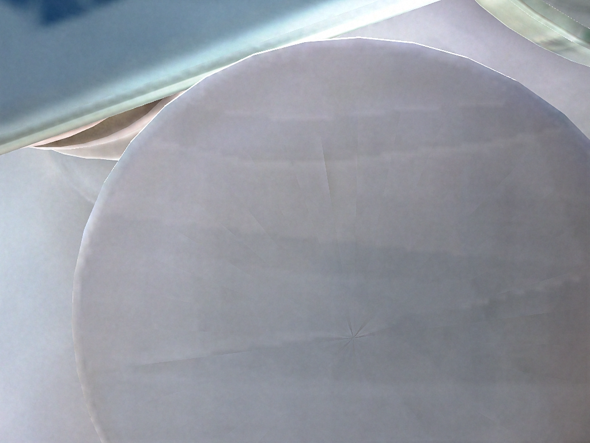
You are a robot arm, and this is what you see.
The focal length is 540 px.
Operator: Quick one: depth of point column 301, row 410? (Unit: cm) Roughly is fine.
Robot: Around 6 centimeters
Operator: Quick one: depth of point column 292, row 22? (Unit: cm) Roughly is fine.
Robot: Around 9 centimeters
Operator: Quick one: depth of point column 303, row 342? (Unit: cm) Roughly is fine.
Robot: Around 6 centimeters
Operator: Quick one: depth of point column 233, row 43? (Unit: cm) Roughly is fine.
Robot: Around 10 centimeters
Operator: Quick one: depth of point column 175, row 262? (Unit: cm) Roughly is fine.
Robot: Around 6 centimeters
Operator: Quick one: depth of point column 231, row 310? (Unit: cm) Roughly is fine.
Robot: Around 6 centimeters
